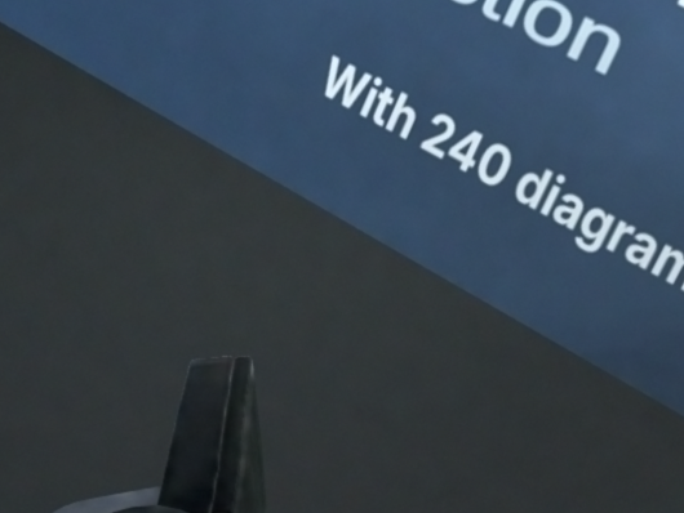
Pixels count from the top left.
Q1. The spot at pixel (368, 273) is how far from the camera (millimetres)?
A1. 312

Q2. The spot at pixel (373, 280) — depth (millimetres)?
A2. 312

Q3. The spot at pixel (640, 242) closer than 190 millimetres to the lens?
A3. Yes

